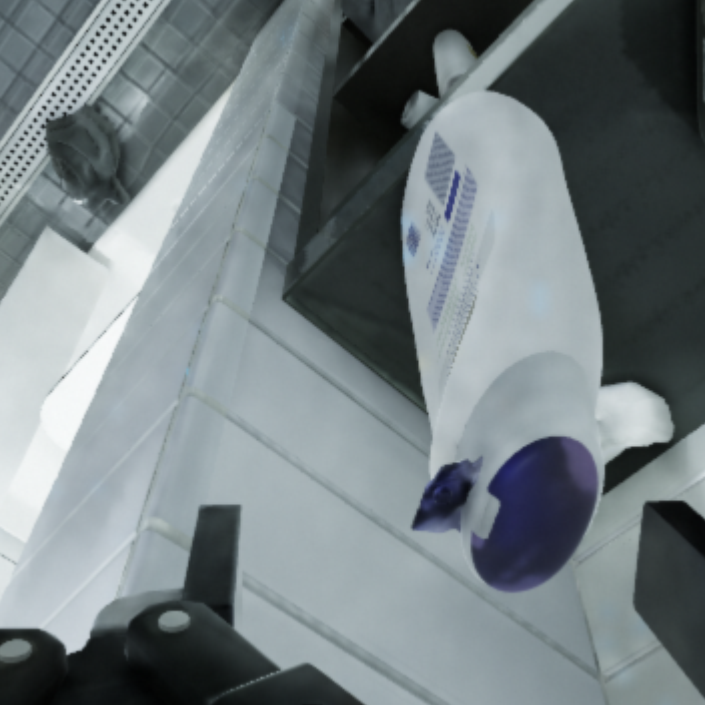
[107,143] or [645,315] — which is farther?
[107,143]

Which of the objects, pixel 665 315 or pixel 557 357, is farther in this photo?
pixel 665 315

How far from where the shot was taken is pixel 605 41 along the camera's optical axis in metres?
0.385

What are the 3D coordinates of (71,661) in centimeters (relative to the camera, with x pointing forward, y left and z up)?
(11.3, 3.5, -3.8)

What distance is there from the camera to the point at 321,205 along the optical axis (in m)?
0.514

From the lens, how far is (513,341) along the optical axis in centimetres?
23.8

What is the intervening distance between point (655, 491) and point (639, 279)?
4.49 inches

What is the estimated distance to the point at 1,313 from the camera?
1.184 m

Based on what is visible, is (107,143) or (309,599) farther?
(107,143)

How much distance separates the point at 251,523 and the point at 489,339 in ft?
0.399

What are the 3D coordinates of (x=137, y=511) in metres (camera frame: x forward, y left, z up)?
(0.303, 0.071, -0.052)

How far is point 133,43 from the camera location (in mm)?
1288

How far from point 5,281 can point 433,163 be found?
4.106 ft

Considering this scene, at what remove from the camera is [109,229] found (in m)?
1.429

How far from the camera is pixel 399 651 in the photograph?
0.333 meters

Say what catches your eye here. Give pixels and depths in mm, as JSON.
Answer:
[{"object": "white lotion bottle", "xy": [529, 257], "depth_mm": 252}]

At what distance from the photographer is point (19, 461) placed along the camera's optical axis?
3.437 feet

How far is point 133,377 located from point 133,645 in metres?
0.358
